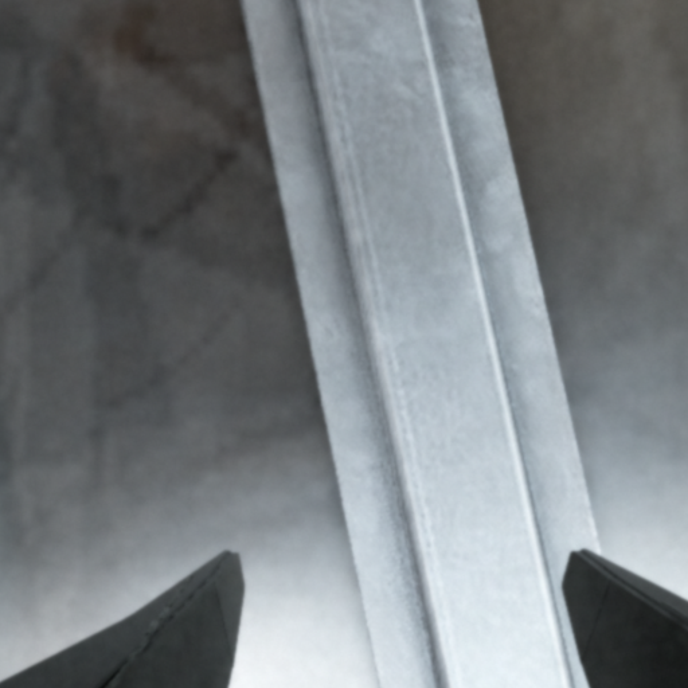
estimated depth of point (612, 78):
8.8 inches.
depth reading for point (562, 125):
8.8 inches.
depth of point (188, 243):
9.0 inches.
